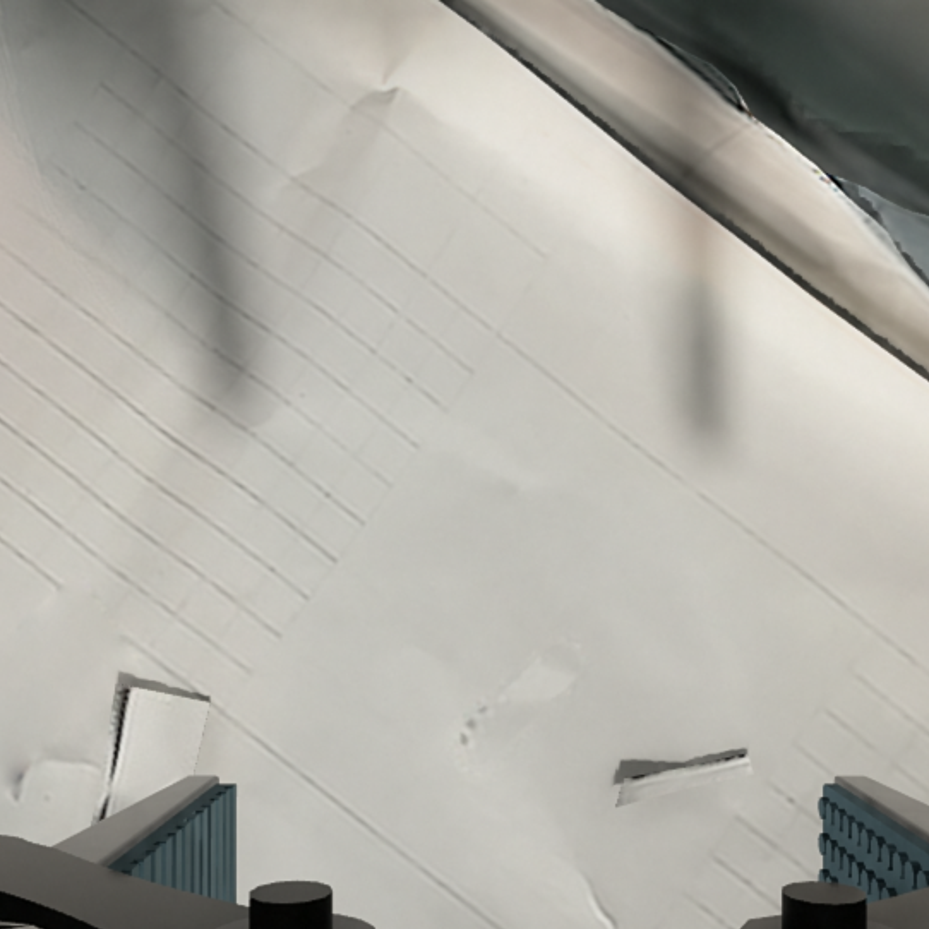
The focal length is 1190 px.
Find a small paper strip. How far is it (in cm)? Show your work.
Location: (724, 767)
Opposite edges: (619, 793), (750, 761)
Size in the image = √((750 - 619)² + (793 - 761)²) = 135 px
Actual size ≈ 2.8 cm
Distance from the camera = focal length · actual size / size in the image = 1190 · 2.8 / 135 = 24.7 cm
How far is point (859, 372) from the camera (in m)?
0.237
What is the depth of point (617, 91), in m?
0.240
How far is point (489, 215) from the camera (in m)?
0.243
